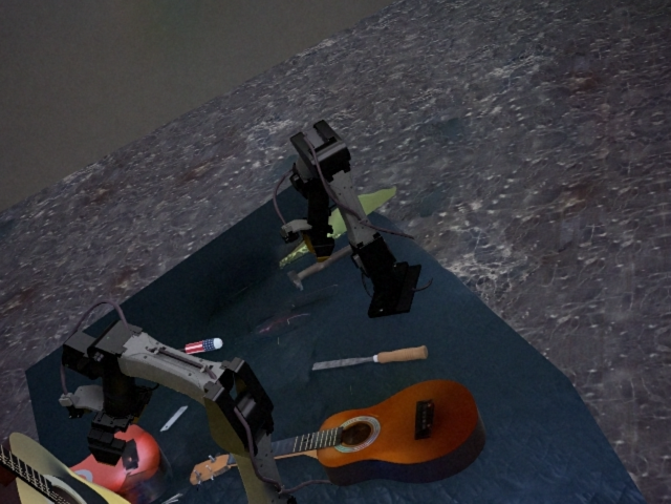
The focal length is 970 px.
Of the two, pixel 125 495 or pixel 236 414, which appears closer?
pixel 236 414

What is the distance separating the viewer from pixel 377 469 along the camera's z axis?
185.6 centimetres

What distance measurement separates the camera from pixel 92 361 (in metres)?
1.561

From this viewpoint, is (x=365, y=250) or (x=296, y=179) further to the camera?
(x=296, y=179)

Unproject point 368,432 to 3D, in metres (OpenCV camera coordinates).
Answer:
(0.066, 0.361, 1.936)

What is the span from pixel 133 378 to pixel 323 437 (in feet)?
1.500

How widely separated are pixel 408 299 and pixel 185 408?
59.2 cm

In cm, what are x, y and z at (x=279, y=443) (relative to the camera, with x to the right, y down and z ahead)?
(-11.5, 39.1, 197.1)

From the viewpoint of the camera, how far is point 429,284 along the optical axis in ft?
7.608

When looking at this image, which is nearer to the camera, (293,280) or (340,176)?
(340,176)

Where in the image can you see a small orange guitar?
(402, 438)

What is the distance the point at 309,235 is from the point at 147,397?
0.877m

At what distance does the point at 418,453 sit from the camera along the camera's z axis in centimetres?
180.6

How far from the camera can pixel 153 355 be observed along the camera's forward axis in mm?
1543

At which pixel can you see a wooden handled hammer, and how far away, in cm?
(305, 273), 257.4 cm

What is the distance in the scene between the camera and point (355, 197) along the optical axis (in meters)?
2.255

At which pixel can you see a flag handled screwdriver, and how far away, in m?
[211, 344], 2.450 m

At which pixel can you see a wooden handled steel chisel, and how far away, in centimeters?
[381,356], 215.0 centimeters

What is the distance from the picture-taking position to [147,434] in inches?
85.52

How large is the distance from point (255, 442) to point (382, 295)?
0.837 m

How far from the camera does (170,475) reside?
210.0cm
